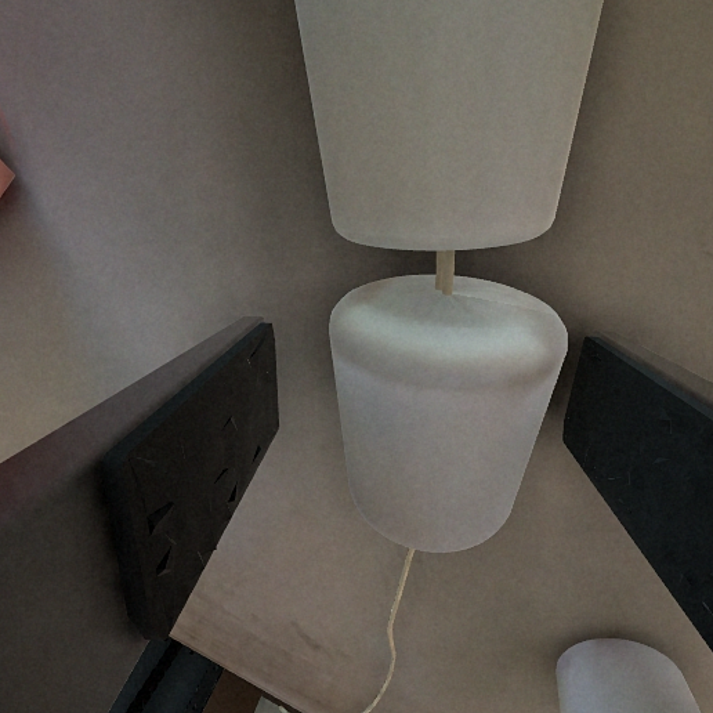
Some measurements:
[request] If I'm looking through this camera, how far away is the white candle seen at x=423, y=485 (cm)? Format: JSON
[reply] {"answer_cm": 5.7}
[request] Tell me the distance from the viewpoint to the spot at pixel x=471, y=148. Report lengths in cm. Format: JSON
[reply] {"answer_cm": 3.8}
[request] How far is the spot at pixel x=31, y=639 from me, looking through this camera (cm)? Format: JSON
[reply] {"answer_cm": 3.1}
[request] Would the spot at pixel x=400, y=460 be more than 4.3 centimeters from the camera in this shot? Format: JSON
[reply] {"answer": true}
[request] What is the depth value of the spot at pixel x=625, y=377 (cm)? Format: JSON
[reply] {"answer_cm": 5.7}
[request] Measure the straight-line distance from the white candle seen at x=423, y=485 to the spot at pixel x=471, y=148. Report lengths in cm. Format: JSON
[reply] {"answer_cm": 4.5}
